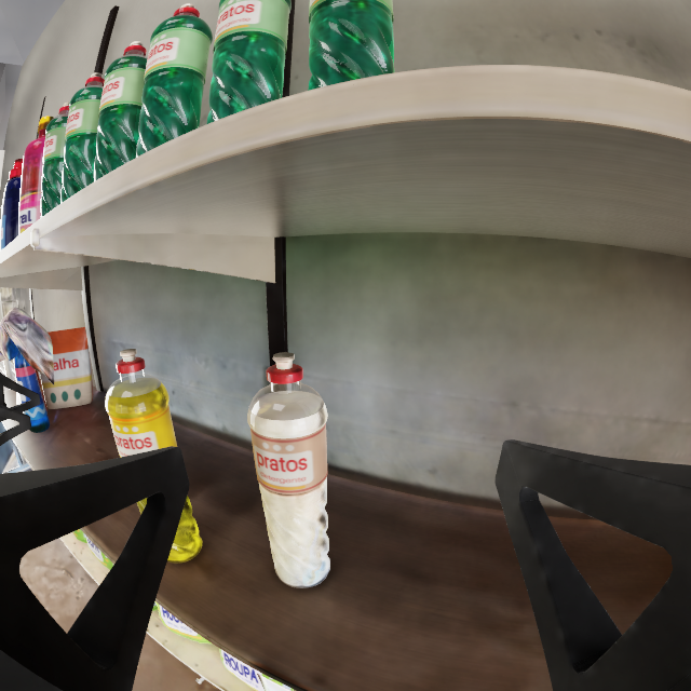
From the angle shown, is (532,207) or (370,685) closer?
(532,207)

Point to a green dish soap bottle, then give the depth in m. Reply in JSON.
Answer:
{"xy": [187, 39], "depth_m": 0.204}

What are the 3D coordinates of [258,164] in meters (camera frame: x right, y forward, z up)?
(-0.029, 0.104, 0.061)

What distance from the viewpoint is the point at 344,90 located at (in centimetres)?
7.2

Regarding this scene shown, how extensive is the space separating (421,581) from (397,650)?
3.49 inches

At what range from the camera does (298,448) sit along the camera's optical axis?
247mm

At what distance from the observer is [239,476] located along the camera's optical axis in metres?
0.485

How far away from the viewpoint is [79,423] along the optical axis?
0.598 metres

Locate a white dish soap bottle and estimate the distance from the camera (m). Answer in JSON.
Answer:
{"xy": [296, 439], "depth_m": 0.245}

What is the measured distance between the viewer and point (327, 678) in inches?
7.49

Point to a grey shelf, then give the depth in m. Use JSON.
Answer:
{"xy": [431, 172], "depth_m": 0.115}

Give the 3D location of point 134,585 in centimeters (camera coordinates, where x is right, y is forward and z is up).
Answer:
(-4.8, 5.5, -5.5)

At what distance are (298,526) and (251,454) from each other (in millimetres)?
311

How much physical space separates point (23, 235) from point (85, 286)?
0.656 metres

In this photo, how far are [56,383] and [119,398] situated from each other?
0.648 metres

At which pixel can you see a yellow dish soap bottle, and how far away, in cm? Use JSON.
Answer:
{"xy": [132, 401], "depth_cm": 25.5}

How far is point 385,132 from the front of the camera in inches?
3.03

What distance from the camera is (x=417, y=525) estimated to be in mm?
385

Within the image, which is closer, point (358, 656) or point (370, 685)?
point (370, 685)

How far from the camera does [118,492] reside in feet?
0.185
